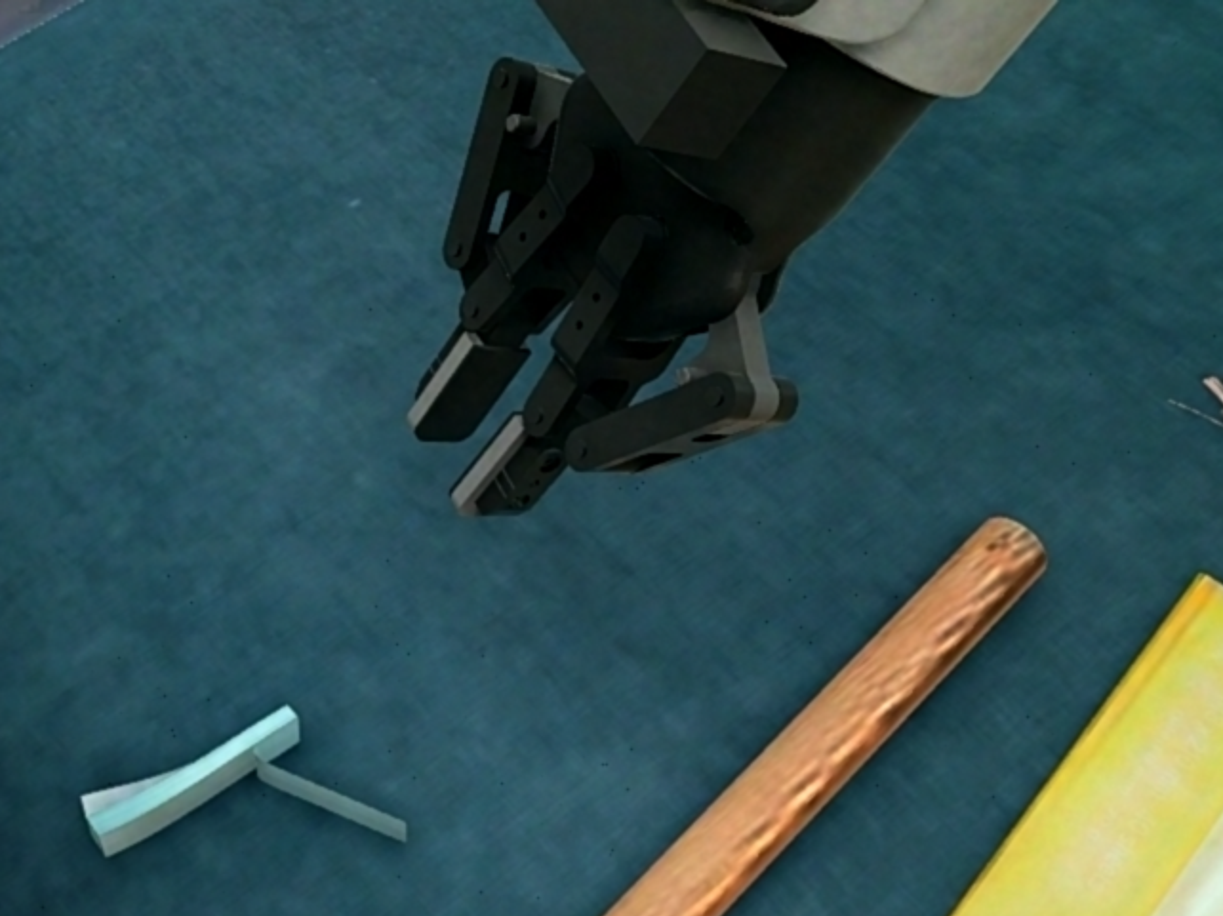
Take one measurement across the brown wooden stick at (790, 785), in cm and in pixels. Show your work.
Physical size ≈ 2.5 cm
Edges: (759, 756), (817, 810)
Size in the image = √((817 − 759)² + (810 − 756)²) = 79 px
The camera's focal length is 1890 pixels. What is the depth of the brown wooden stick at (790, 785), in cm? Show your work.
Depth = focal length × physical size / size in the image = 1890 × 2.5 / 79 = 59.8 cm
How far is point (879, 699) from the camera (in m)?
0.620
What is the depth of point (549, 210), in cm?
49.7
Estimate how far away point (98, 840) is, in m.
0.612
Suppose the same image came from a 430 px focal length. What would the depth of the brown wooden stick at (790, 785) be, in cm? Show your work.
Depth = focal length × physical size / size in the image = 430 × 2.5 / 79 = 13.6 cm
